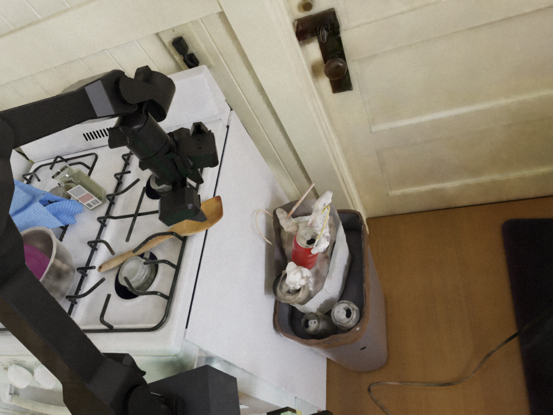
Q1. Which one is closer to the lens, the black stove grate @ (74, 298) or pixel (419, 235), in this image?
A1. the black stove grate @ (74, 298)

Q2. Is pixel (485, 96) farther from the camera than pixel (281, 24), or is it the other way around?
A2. pixel (485, 96)

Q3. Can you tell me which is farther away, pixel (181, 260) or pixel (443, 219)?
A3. pixel (443, 219)

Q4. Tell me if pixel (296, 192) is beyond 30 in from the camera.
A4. yes

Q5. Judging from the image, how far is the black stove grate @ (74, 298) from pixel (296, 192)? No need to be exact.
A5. 31 in

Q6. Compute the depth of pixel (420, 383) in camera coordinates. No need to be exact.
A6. 50 in

